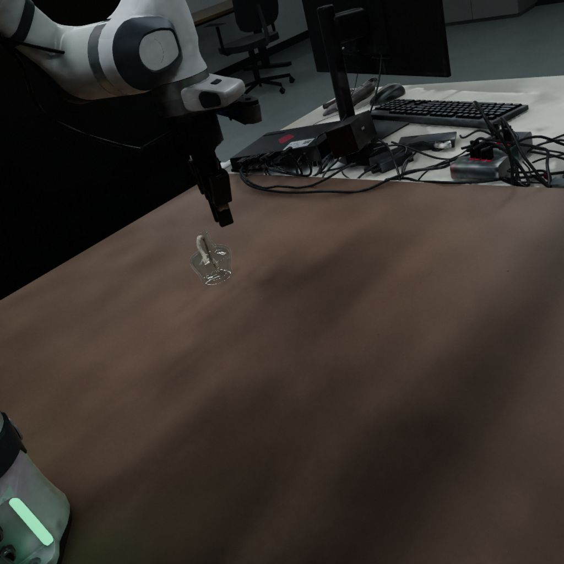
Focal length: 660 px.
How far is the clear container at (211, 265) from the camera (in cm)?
118.8
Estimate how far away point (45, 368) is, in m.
1.10
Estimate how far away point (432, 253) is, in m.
1.11
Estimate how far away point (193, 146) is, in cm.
96.9
